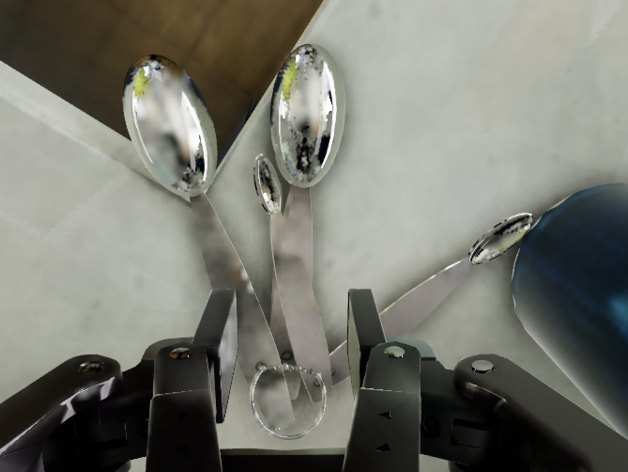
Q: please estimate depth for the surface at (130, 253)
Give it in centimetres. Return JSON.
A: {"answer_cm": 23}
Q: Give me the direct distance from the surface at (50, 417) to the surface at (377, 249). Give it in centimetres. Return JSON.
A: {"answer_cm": 14}
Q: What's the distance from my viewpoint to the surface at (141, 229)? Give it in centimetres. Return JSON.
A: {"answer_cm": 22}
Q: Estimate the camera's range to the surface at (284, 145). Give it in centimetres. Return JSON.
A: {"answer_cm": 21}
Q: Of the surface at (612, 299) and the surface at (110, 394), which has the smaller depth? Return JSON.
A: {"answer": "surface at (110, 394)"}
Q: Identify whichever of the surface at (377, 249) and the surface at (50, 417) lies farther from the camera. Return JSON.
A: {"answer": "surface at (377, 249)"}
